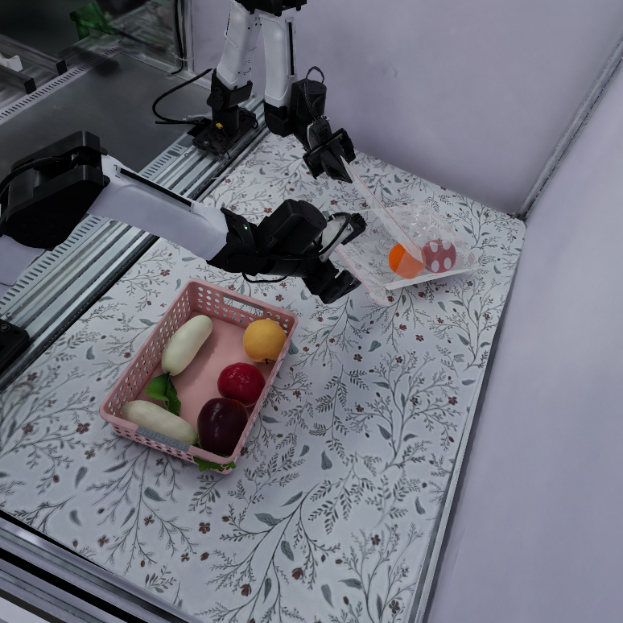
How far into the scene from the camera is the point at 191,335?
0.892 m

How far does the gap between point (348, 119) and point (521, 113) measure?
0.451 m

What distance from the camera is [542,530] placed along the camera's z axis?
0.502m

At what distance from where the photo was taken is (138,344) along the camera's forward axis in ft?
3.044

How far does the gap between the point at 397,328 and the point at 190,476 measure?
48.0 cm

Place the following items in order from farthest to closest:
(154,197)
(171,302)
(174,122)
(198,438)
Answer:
(174,122), (171,302), (198,438), (154,197)

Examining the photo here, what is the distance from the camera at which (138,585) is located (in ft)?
2.293

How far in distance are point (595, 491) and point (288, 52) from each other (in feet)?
3.080

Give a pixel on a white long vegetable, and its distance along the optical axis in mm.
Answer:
(177,361), 865 mm

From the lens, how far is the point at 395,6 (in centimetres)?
115.8

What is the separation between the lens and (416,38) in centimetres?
118.4

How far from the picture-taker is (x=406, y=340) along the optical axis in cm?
101.3

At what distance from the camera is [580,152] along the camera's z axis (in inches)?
41.78

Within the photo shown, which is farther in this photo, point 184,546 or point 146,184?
point 184,546

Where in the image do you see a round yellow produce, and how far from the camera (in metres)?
(270,340), 0.882 metres

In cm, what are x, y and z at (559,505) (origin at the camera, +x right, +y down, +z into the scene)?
(24.7, 19.3, 48.9)

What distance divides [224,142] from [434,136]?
1.751ft

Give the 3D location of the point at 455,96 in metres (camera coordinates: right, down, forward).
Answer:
(0.350, -0.518, 1.233)

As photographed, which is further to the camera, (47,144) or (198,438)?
(47,144)

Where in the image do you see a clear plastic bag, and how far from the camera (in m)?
(419, 266), 1.001 m
